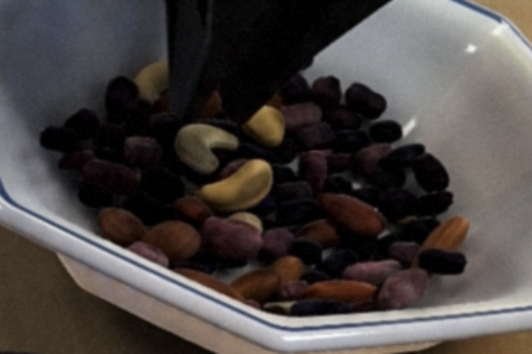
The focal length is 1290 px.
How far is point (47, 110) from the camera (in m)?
0.335
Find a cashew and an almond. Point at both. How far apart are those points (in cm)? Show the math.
Cashew: at (201, 160), depth ≈ 33.7 cm
Almond: at (353, 220), depth ≈ 33.7 cm
Gap in the image plane ≈ 4.3 cm
Depth gap = 33.7 - 33.7 = 0.0 cm
Distance = sqrt(gap in the image plane^2 + depth gap^2) = sqrt(4.3^2 + 0.0^2) = 4.3 cm
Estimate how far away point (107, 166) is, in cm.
32.5
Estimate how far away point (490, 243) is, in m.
0.329
